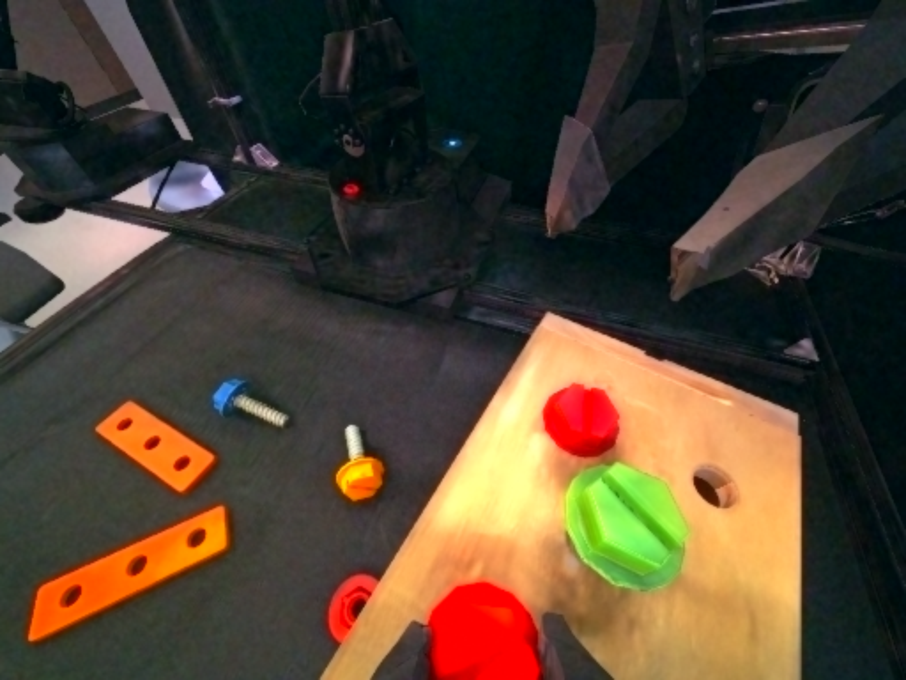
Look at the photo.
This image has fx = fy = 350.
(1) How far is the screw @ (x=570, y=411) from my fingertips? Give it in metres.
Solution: approx. 0.084m
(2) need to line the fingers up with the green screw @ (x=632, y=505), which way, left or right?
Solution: right
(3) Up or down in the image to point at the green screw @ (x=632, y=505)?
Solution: up
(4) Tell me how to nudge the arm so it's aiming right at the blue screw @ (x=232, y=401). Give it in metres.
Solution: 0.189m to the left, then 0.009m up
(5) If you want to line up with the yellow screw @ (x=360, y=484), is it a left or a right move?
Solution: left
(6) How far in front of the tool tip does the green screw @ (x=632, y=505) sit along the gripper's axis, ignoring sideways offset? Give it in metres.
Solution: approx. 0.007m
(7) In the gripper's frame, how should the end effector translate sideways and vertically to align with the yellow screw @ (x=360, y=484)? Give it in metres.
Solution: 0.072m to the left, then 0.036m down
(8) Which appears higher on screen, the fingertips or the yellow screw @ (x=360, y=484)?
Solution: the yellow screw @ (x=360, y=484)
